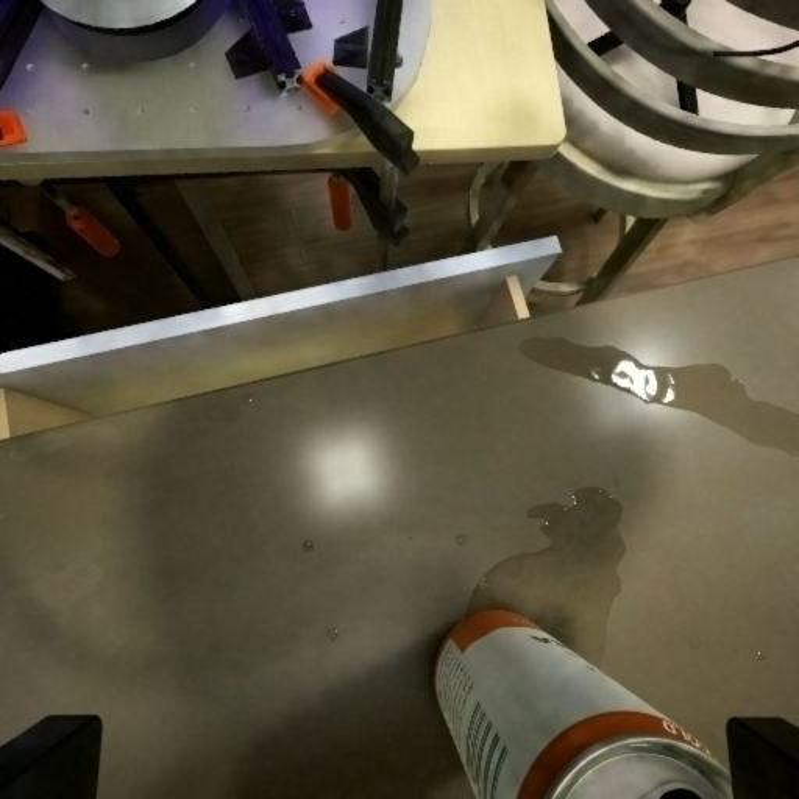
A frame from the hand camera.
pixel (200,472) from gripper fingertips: 19.1 centimeters
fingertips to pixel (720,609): 23.6 centimeters
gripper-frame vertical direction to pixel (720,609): down
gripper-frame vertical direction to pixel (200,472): up
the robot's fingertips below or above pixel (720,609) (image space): below
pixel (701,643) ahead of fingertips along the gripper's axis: 17.3 centimeters
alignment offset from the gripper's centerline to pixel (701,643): 14.4 centimeters to the right and 4.1 centimeters down
